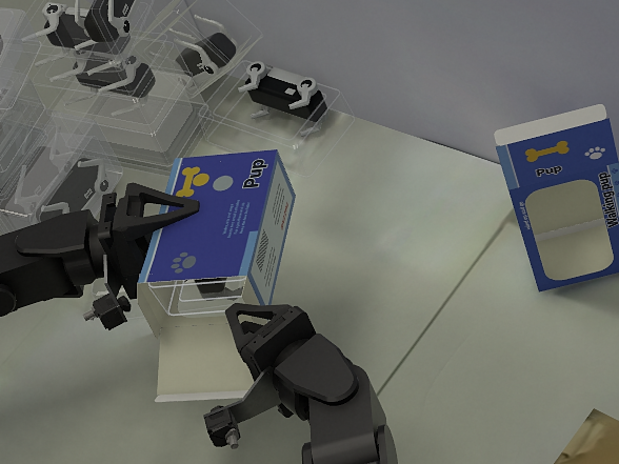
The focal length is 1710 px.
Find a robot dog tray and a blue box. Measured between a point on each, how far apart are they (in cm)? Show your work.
Robot dog tray: pixel (325, 108), depth ≈ 205.5 cm
Blue box: pixel (559, 195), depth ≈ 185.6 cm
Offset across the image ≈ 28.4 cm
Depth offset = 205.5 - 185.6 = 19.9 cm
Total distance = sqrt(offset across the image^2 + depth offset^2) = sqrt(28.4^2 + 19.9^2) = 34.7 cm
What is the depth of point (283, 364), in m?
1.561
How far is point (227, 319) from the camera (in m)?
1.649
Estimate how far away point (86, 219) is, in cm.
177.0
